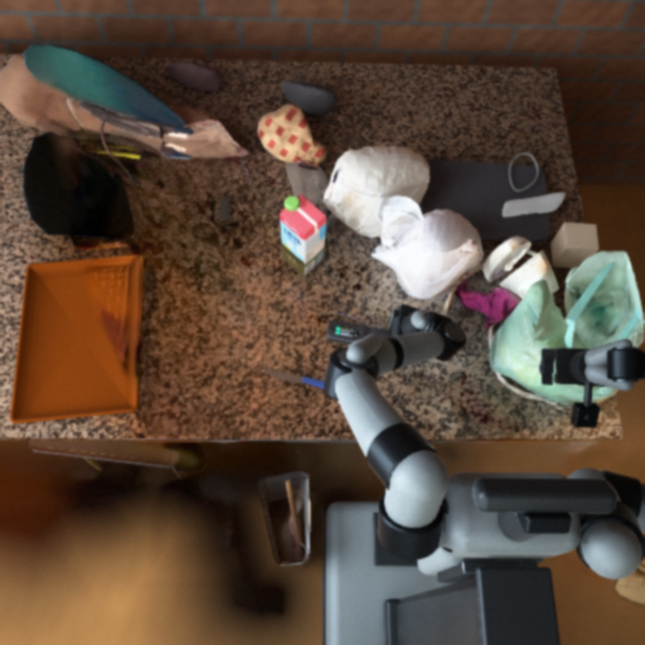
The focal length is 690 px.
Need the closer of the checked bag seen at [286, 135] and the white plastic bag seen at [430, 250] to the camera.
white plastic bag
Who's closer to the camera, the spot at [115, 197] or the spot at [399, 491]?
spot at [399, 491]
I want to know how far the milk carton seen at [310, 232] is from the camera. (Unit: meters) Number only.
1.52
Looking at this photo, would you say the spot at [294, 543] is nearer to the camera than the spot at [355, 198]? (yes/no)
No
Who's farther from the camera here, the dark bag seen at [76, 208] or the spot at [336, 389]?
dark bag seen at [76, 208]
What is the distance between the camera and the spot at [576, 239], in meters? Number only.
1.65
